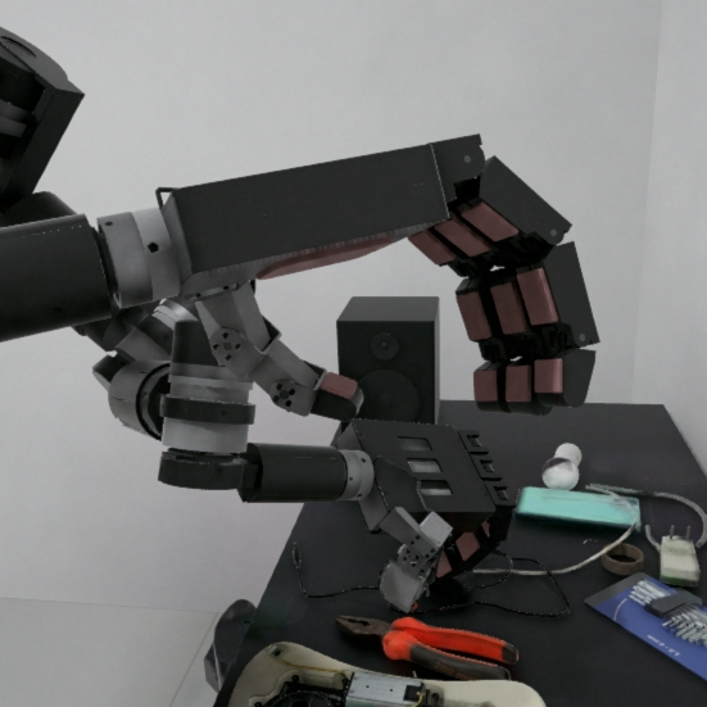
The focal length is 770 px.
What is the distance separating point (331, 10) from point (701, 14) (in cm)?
76.5

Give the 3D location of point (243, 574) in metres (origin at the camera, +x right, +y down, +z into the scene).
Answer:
(-0.314, 0.628, 2.201)

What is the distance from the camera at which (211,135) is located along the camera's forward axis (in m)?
1.829

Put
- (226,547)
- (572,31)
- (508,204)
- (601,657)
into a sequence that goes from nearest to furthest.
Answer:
(508,204)
(601,657)
(572,31)
(226,547)

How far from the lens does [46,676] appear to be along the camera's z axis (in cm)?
202.1

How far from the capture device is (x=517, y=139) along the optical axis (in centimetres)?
172.8

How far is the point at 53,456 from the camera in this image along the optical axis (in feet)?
7.138

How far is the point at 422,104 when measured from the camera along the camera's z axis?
1.736 meters

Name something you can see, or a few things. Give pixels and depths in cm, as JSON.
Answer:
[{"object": "blue package", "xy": [676, 634], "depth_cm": 85.1}, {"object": "silver motor", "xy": [390, 694], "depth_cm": 70.3}, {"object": "white charger", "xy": [681, 554], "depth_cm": 96.4}, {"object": "pliers", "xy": [415, 635], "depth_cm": 85.6}, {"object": "teal slab", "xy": [615, 515], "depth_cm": 108.4}]

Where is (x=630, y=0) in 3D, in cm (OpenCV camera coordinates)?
(57.4, -73.1, 161.1)

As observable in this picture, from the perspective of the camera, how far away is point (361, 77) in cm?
173.8

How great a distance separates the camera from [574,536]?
105.9 centimetres

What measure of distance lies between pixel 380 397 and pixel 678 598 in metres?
0.600

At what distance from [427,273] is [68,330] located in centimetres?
96.0

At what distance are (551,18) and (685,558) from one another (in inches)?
46.51

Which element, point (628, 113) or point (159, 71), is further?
point (159, 71)

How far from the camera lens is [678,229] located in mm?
1457

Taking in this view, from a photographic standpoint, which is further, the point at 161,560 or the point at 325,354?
the point at 161,560
